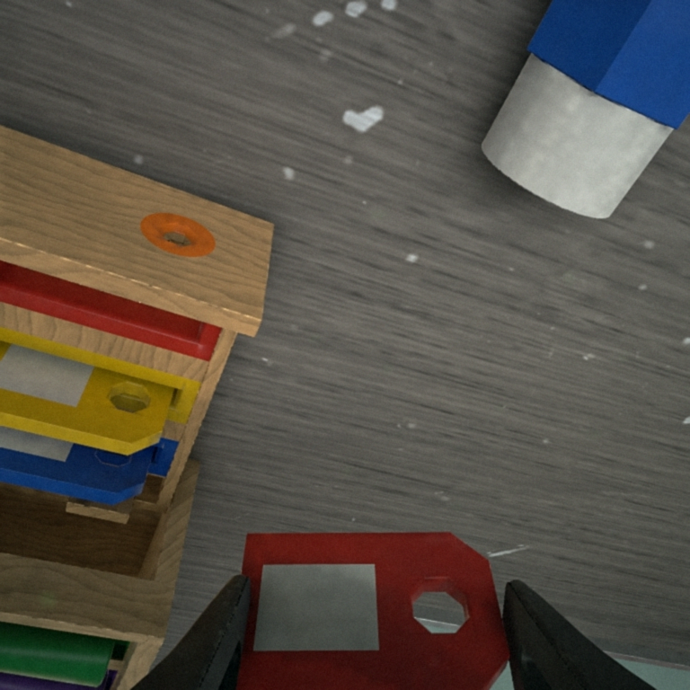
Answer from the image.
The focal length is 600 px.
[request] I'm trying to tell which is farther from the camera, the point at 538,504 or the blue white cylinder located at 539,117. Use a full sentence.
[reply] Of the point at 538,504 and the blue white cylinder located at 539,117, the more distant from the viewpoint is the point at 538,504.
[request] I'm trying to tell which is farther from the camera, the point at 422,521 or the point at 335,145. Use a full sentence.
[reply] Of the point at 422,521 and the point at 335,145, the more distant from the viewpoint is the point at 422,521.
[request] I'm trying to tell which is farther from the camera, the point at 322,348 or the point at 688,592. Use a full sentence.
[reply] Of the point at 322,348 and the point at 688,592, the more distant from the viewpoint is the point at 688,592.
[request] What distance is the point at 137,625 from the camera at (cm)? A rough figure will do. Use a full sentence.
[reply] Along the camera's viewing axis, the point at 137,625 is 21 centimeters out.
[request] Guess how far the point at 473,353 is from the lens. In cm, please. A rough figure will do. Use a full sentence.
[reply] The range from the camera to the point at 473,353 is 23 centimeters.
